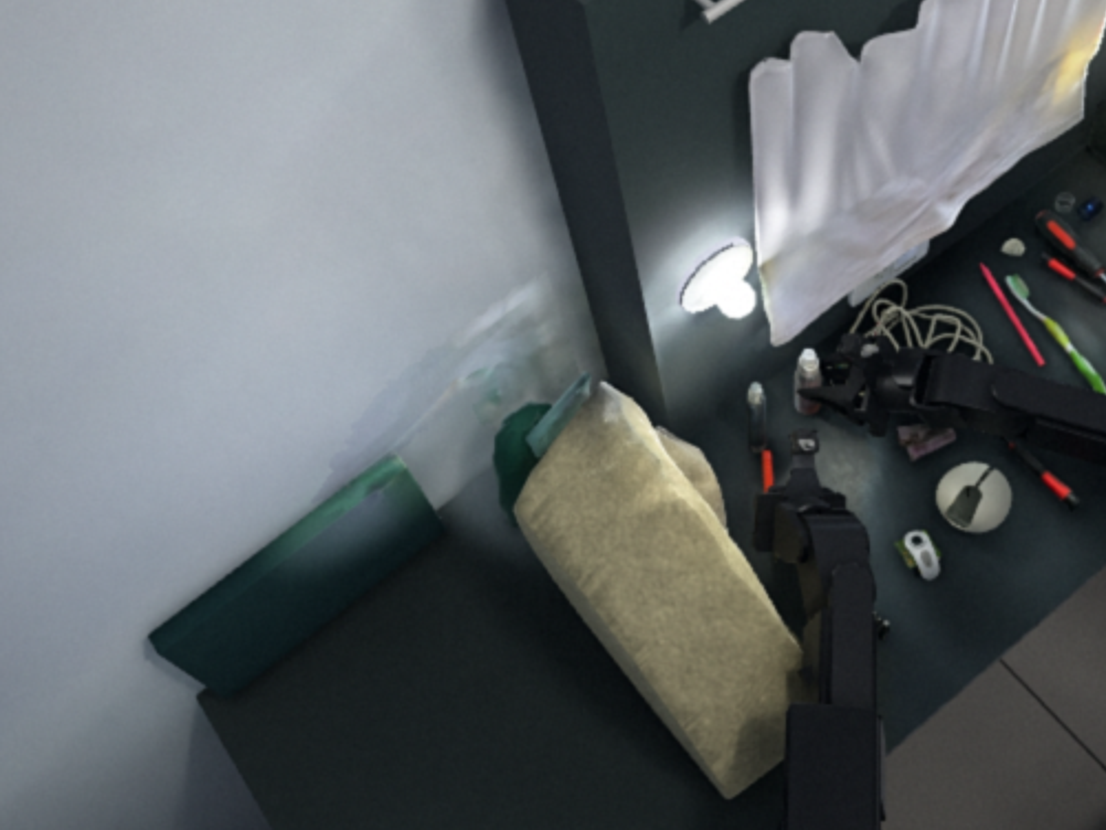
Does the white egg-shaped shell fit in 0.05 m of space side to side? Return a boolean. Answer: false
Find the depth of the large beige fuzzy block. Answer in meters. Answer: 1.40
